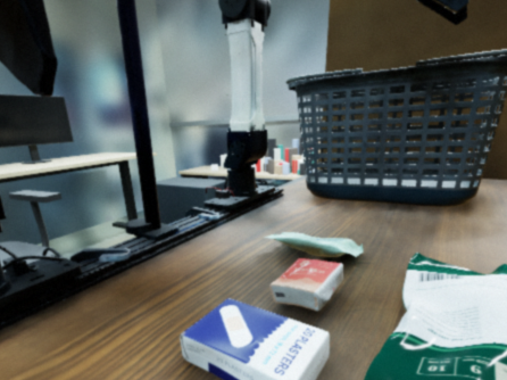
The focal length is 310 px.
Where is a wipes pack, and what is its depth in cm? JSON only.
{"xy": [314, 246], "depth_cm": 41.4}
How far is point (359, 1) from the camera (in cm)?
99.7
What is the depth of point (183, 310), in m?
0.334
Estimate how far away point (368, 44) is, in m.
1.006
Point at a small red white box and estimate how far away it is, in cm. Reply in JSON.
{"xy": [309, 285], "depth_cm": 30.9}
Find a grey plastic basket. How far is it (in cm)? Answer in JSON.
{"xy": [337, 90], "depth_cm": 63.4}
